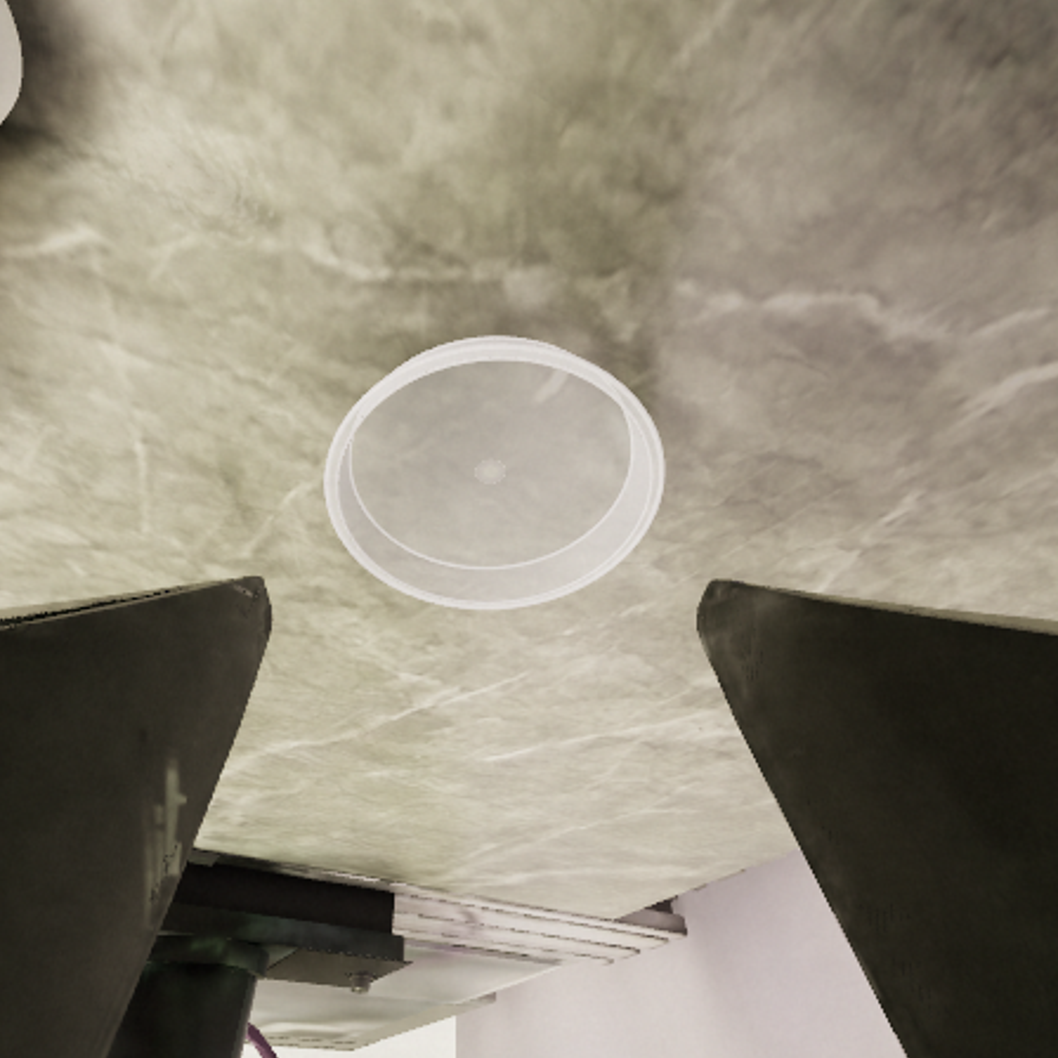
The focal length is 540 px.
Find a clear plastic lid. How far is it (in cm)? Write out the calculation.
Location: (485, 435)
Endpoints: (324, 472), (663, 472)
Apparent span = 663 - 324 = 339 px
Real span ≈ 6.6 cm
Distance = focal length * real span / apparent span = 540 * 6.6 / 339 = 10.5 cm
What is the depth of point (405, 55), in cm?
7.5
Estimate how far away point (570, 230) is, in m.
0.089
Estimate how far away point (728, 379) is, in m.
0.106
